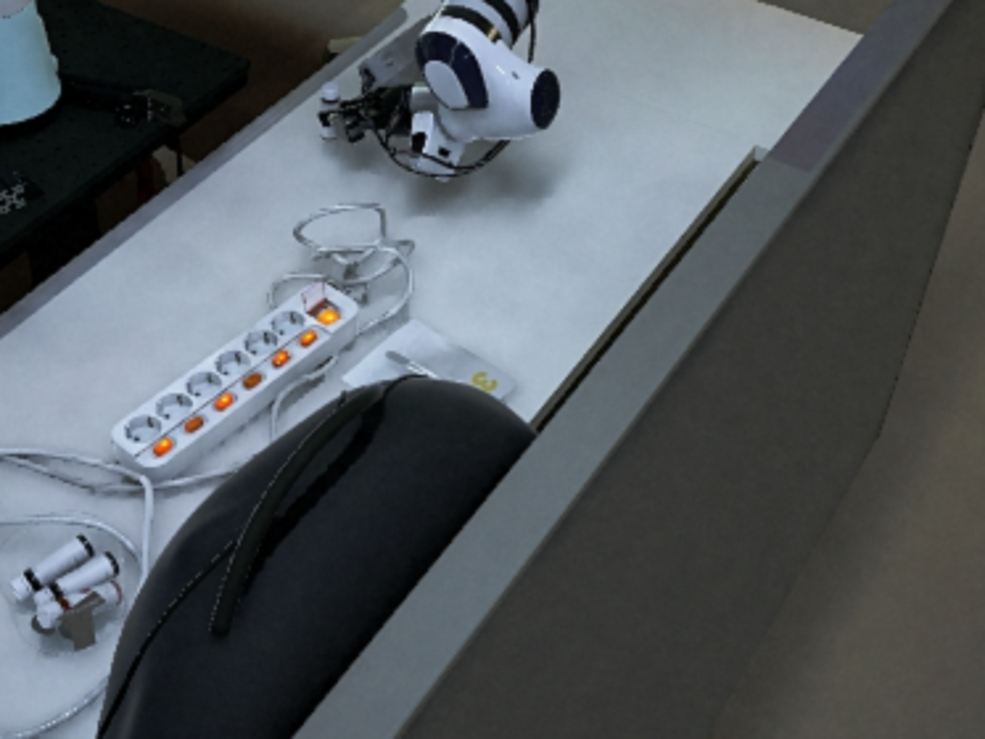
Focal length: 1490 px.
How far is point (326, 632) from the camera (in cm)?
90.2
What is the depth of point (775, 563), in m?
2.045
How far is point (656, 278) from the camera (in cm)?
183.1
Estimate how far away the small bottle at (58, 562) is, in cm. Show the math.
Real size ≈ 6.8 cm
Edges: (25, 585), (89, 543)
Size in pixels = √((89 − 25)² + (585 − 543)²) = 77 px
Distance from the camera = focal length × real size / size in pixels = 1490 × 6.8 / 77 = 131.6 cm
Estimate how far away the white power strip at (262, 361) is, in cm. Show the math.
Real size ≈ 32.5 cm
Edges: (123, 466), (353, 294)
Size in pixels = √((353 − 123)² + (466 − 294)²) = 287 px
Distance from the camera = focal length × real size / size in pixels = 1490 × 32.5 / 287 = 168.7 cm
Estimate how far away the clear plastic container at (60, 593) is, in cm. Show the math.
Real size ≈ 13.0 cm
Edges: (60, 512), (60, 653)
Size in pixels = 653 − 512 = 141 px
Distance from the camera = focal length × real size / size in pixels = 1490 × 13.0 / 141 = 137.4 cm
